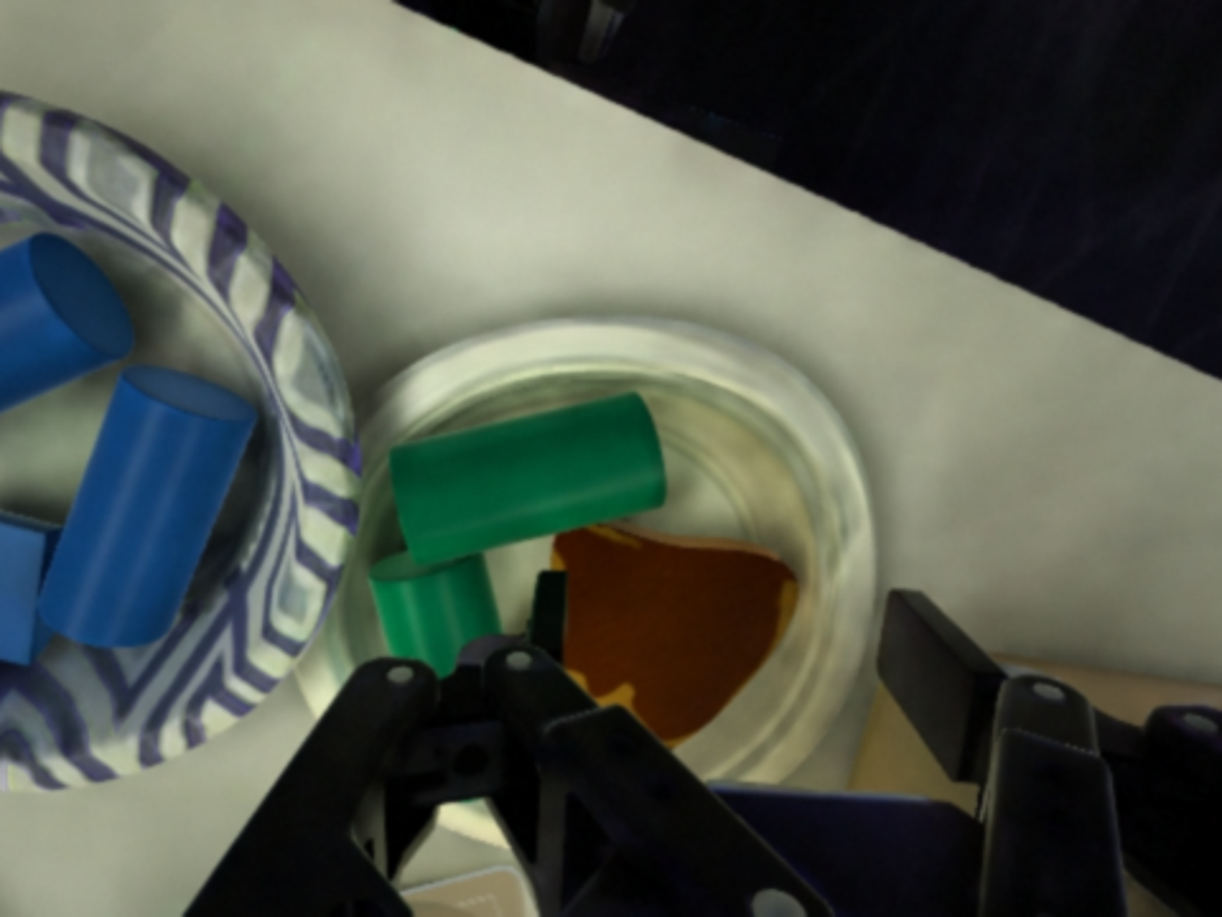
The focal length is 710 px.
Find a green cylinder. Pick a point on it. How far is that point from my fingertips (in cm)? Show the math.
Where the fingertips would meet: at (717, 602), depth ≈ 16.7 cm
Green cylinder: at (563, 477), depth ≈ 15.6 cm
Forward = object depth - fingertip depth = 15.6 - 16.7 = -1.1 cm
Right of the fingertips ≈ -3.6 cm
Down from the fingertips ≈ -3.0 cm
Distance = √(forward² + right² + down²) = √((-1.1)² + (-3.6)² + (-3.0)²) = 4.8 cm
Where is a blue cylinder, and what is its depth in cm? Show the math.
Pixel: (120, 526)
Opposite edges: (97, 646), (195, 375)
Apparent size = √((195 - 97)² + (646 - 375)²) = 288 px
Physical size ≈ 6.5 cm
Distance = focal length × physical size / apparent size = 710 × 6.5 / 288 = 16.0 cm
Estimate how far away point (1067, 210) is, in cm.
90.3
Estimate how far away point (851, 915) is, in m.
0.074
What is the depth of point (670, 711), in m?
0.188
